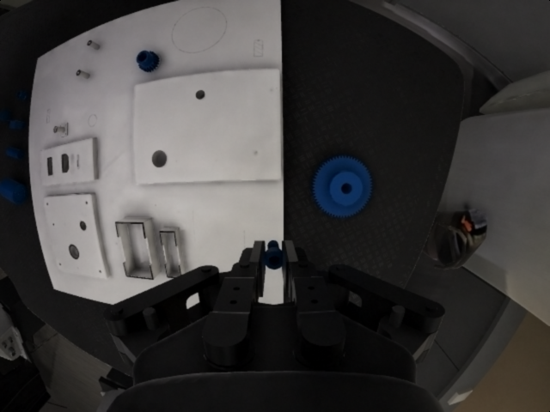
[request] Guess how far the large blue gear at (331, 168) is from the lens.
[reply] 0.222 metres
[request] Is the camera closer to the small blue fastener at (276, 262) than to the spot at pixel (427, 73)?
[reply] Yes
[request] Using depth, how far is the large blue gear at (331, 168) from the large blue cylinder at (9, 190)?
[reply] 0.469 metres
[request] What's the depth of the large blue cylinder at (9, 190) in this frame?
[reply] 0.197 metres
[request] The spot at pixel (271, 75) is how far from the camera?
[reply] 0.195 metres
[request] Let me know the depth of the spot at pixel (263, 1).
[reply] 0.188 metres
